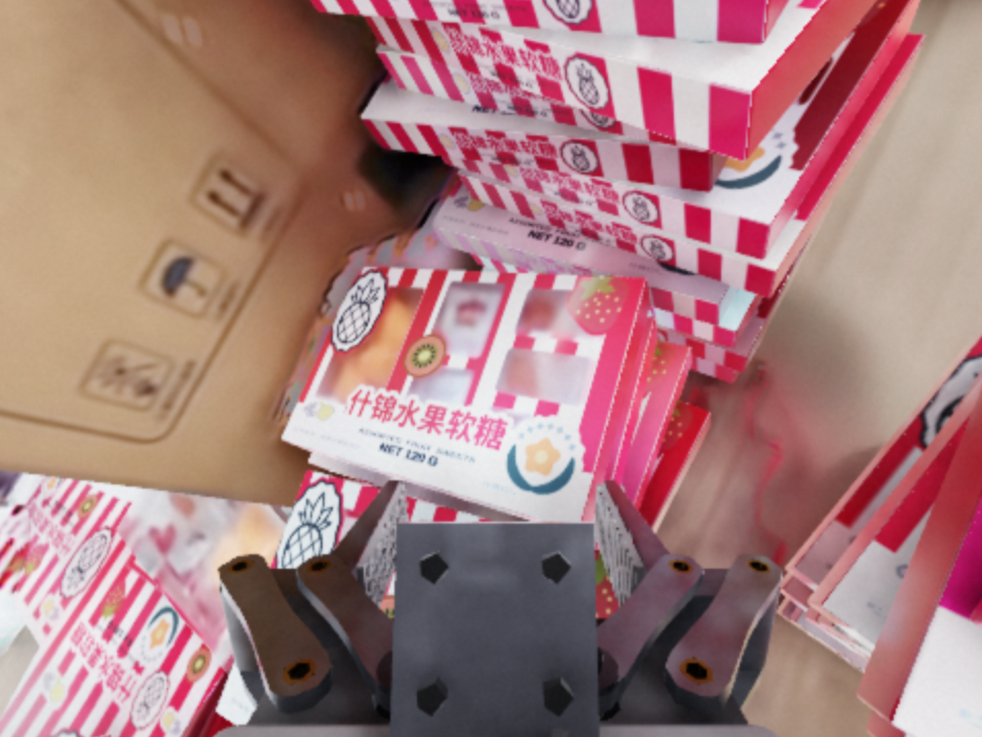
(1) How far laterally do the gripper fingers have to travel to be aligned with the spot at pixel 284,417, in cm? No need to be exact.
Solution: left: 15
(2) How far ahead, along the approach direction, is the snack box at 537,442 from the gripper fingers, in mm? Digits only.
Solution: 38
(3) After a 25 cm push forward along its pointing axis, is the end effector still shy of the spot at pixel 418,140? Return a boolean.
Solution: False
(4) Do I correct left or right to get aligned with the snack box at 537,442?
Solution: right
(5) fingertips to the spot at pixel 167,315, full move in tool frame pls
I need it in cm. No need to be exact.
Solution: left: 17, up: 7, forward: 7
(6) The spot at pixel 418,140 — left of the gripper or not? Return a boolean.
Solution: True
